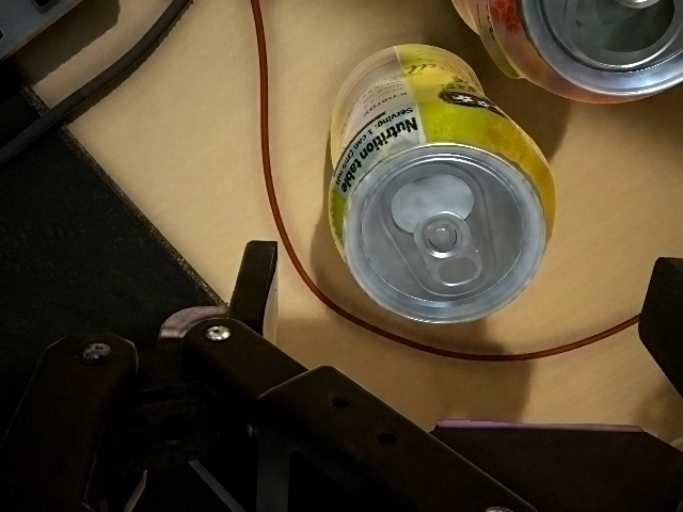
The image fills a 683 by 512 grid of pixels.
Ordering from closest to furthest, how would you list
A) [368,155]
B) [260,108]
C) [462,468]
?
[462,468]
[368,155]
[260,108]

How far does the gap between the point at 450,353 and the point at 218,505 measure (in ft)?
0.521

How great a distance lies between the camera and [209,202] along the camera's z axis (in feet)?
1.017

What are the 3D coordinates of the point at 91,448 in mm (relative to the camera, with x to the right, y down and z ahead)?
(-33, 25, 91)

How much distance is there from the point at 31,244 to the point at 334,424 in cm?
26.7

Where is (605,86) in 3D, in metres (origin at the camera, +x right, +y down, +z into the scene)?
(0.063, -0.041, 0.168)

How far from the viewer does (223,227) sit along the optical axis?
31.5cm

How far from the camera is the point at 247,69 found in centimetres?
28.5

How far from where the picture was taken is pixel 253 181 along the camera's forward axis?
30.6 centimetres

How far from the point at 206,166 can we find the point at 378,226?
0.442 feet

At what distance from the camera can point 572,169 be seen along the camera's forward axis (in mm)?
302

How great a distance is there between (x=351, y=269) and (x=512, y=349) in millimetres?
175

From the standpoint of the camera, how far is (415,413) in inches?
14.18

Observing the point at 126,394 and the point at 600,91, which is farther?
the point at 600,91

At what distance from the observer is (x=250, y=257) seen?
146 mm

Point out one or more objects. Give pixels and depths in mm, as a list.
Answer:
- mouse cable (273,205): 307 mm
- keyboard cable (125,63): 276 mm
- yellow soda can (427,161): 181 mm

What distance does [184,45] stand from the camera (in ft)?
0.920

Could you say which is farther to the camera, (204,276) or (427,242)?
(204,276)
